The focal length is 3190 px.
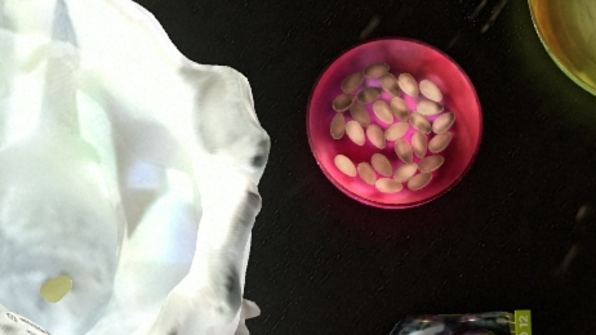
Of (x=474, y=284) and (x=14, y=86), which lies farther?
(x=474, y=284)

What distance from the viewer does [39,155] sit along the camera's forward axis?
2.084 metres

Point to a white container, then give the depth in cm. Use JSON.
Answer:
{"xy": [69, 170], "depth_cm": 210.6}

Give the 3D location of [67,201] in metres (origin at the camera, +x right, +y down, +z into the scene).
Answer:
(-0.156, 0.023, 2.157)

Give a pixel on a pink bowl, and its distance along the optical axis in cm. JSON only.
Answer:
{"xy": [359, 57], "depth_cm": 222.4}

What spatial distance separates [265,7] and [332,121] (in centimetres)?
9.9

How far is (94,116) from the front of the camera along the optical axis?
2025 mm

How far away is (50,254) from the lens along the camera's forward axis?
2.173 m

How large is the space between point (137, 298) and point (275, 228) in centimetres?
19.0

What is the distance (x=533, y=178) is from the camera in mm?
2233

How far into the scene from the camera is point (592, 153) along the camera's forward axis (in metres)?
2.240

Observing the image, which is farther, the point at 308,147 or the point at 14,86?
the point at 308,147

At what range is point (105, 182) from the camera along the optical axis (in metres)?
2.088

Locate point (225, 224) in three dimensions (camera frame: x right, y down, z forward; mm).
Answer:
(-43, 34, 1862)

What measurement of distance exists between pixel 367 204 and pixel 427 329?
0.314ft

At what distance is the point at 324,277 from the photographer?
2206 mm

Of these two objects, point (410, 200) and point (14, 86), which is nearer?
point (14, 86)

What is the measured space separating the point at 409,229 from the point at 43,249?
10.06 inches

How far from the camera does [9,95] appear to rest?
199.8cm
